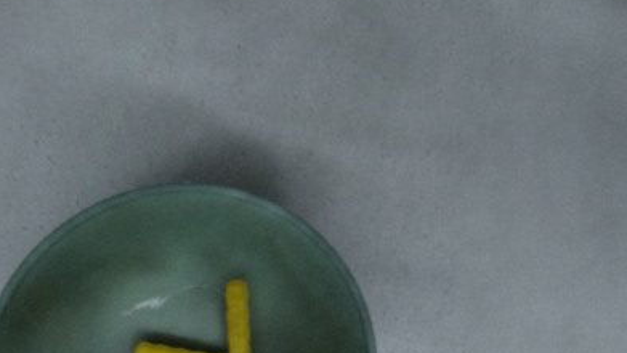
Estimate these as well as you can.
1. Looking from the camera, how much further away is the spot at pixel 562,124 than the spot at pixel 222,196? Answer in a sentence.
The spot at pixel 562,124 is farther from the camera than the spot at pixel 222,196 by 5.1 inches.
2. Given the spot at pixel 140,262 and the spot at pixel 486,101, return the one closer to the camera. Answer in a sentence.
Of the spot at pixel 140,262 and the spot at pixel 486,101, nearest the camera position is the spot at pixel 140,262.
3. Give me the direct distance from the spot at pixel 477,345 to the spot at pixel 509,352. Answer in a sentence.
The distance from the spot at pixel 477,345 to the spot at pixel 509,352 is 0.9 inches.
